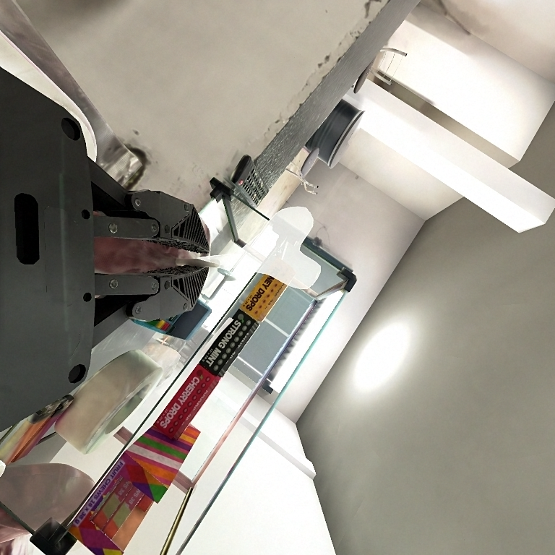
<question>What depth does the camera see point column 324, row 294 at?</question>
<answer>45.1cm.</answer>
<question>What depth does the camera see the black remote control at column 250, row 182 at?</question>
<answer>39.7cm.</answer>
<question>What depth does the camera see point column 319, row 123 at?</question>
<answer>59.5cm.</answer>
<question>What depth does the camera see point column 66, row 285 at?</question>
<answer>6.6cm.</answer>
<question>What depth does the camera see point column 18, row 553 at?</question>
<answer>31.9cm.</answer>
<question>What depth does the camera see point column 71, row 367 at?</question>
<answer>6.8cm.</answer>
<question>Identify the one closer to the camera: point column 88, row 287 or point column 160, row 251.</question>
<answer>Point column 88, row 287.</answer>
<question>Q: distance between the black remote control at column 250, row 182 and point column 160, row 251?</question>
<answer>25.4cm.</answer>
